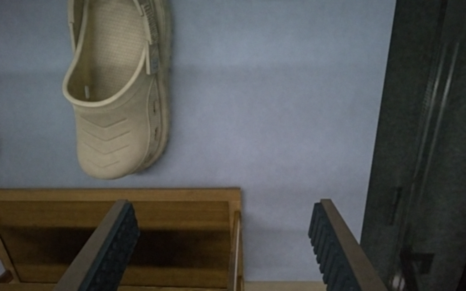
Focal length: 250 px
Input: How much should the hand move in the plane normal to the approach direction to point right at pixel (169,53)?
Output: 79 mm left, 28 mm up
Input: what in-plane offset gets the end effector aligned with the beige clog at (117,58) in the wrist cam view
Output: 139 mm left, 25 mm up
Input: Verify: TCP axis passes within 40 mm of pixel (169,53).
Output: Nope
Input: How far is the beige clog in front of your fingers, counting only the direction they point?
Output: 228 mm
